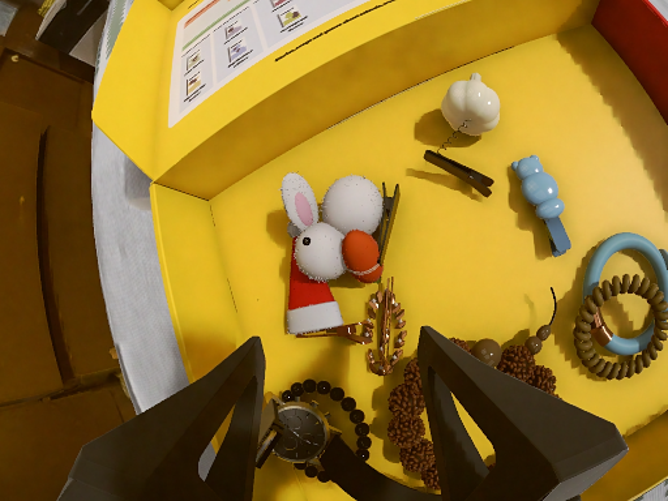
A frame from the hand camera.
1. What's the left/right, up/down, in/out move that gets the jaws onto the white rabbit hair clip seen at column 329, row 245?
4 millimetres left, 15 millimetres up and 53 millimetres forward to reach the white rabbit hair clip seen at column 329, row 245.
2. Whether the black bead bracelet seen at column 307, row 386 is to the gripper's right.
No.
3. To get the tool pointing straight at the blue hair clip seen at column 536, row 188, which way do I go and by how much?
Translate 102 millimetres right and 48 millimetres up.
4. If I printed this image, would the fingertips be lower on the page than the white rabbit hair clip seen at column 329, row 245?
Yes.
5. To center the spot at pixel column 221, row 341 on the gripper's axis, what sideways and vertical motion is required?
To center the spot at pixel column 221, row 341 on the tool axis, the gripper moves 72 millimetres left and 51 millimetres down.
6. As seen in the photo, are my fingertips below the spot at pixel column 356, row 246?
Yes.
